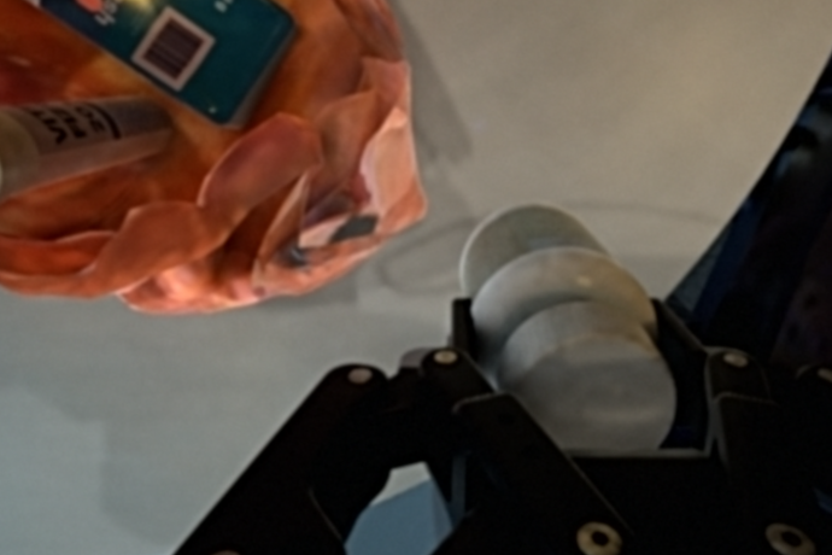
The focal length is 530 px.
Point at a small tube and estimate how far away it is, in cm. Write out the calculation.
Pixel: (150, 126)
Edge pixels: (79, 100), (85, 173)
Size in pixels = √((85 − 79)² + (173 − 100)²) = 73 px
Physical size ≈ 3.0 cm
Distance = focal length × physical size ÷ size in pixels = 530 × 3.0 ÷ 73 = 21.8 cm
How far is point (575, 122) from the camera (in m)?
0.278
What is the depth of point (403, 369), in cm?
12.7
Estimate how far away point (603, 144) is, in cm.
28.3
